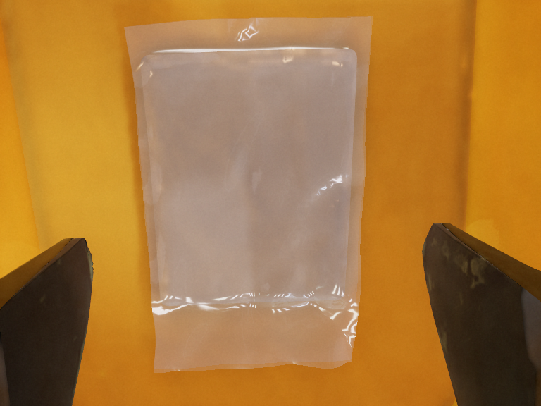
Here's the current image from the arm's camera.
- Need the camera-distance difference: the point at column 415, row 392 minus the point at column 484, row 10. Measure in cm. Reply in plain English.
- Approximately 5.0 cm.
- camera to the white gauze packet near column 237, row 164 distance pls
Measure in cm. Reply in plain English.
- About 19.9 cm from the camera.
- What's the distance from my viewpoint to the point at column 418, row 315 in cm? Reply in plain English.
- Somewhere near 22.7 cm.
